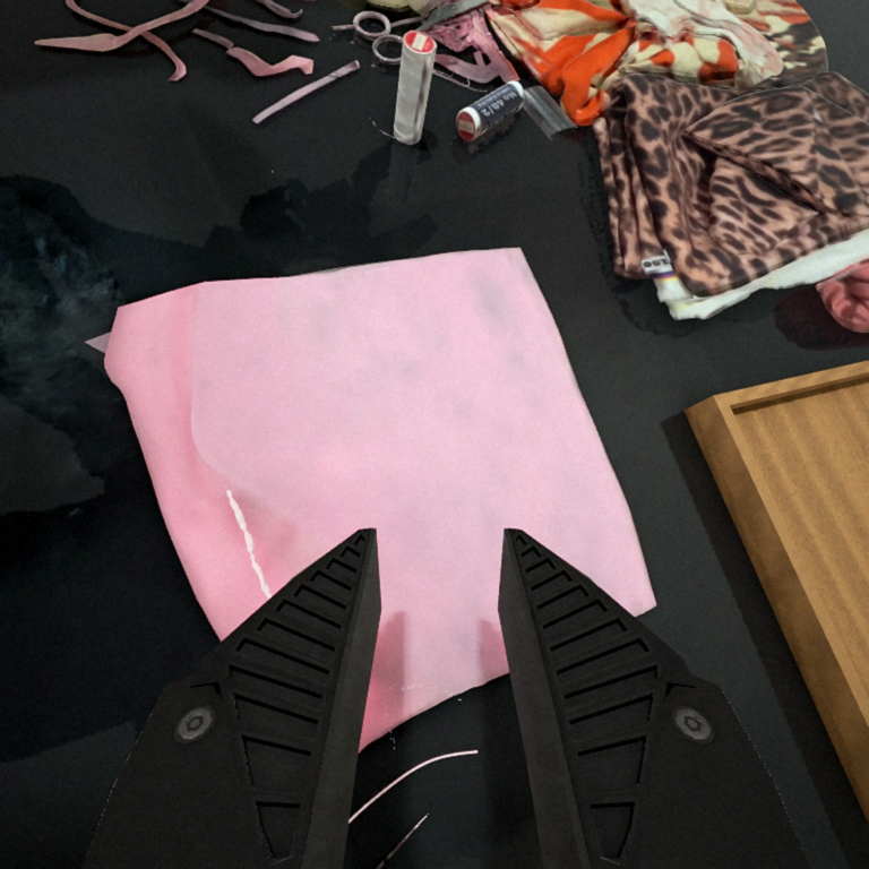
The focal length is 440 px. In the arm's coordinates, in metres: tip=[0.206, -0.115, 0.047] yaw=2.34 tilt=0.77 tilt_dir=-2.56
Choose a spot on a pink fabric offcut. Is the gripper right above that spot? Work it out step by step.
Pink fabric offcut: at (456, 65)
Where the gripper would land: (397, 574)
Offset right in the picture ≈ 0.038 m
Offset up in the picture ≈ 0.387 m
Picture right, in the arm's axes = (cos(yaw), sin(yaw)) = (cos(2.34), sin(2.34)) = (-0.696, 0.718)
Picture up, in the arm's axes = (-sin(yaw), cos(yaw)) = (-0.718, -0.696)
Move = offset right · picture right + offset up · picture up = 0.038 · (-0.696, 0.718) + 0.387 · (-0.718, -0.696) = (-0.304, -0.242) m
New position = tip + move = (0.206, -0.115) + (-0.304, -0.242) = (-0.098, -0.357) m
Distance to move = √((-0.304)² + (-0.242)²) = 0.389 m
Lined up (within 0.02 m)? 0.389 ≥ 0.02, so no
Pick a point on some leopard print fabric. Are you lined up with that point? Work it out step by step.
Leopard print fabric: at (674, 164)
Where the gripper would land: (397, 574)
Offset right in the picture ≈ 0.190 m
Offset up in the picture ≈ 0.281 m
Picture right, in the arm's axes = (cos(yaw), sin(yaw)) = (cos(2.34), sin(2.34)) = (-0.696, 0.718)
Picture up, in the arm's axes = (-sin(yaw), cos(yaw)) = (-0.718, -0.696)
Move = offset right · picture right + offset up · picture up = 0.190 · (-0.696, 0.718) + 0.281 · (-0.718, -0.696) = (-0.334, -0.059) m
New position = tip + move = (0.206, -0.115) + (-0.334, -0.059) = (-0.128, -0.174) m
Distance to move = √((-0.334)² + (-0.059)²) = 0.339 m
Lined up (within 0.02 m)? 0.339 ≥ 0.02, so no
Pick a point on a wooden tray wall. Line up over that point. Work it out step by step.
Wooden tray wall: at (822, 628)
Where the gripper would land: (397, 574)
Offset right in the picture ≈ 0.226 m
Offset up in the picture ≈ -0.027 m
Picture right, in the arm's axes = (cos(yaw), sin(yaw)) = (cos(2.34), sin(2.34)) = (-0.696, 0.718)
Picture up, in the arm's axes = (-sin(yaw), cos(yaw)) = (-0.718, -0.696)
Move = offset right · picture right + offset up · picture up = 0.226 · (-0.696, 0.718) + (-0.027) · (-0.718, -0.696) = (-0.138, 0.181) m
New position = tip + move = (0.206, -0.115) + (-0.138, 0.181) = (0.068, 0.066) m
Distance to move = √((-0.138)² + 0.181²) = 0.228 m
Already lined up (within 0.02 m)? 0.228 ≥ 0.02, so no
